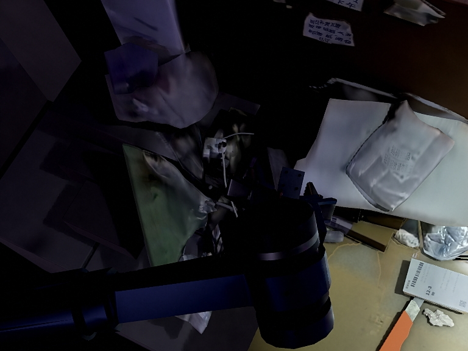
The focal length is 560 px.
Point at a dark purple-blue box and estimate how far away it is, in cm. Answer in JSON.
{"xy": [130, 61], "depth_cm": 126.6}
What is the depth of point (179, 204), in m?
1.28
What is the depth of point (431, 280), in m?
1.07
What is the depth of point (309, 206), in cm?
42.9
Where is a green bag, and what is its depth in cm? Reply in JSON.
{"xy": [170, 221], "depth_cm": 127.9}
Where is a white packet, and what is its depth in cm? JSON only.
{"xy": [392, 161], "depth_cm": 105.0}
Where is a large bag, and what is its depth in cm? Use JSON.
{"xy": [181, 94], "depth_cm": 125.6}
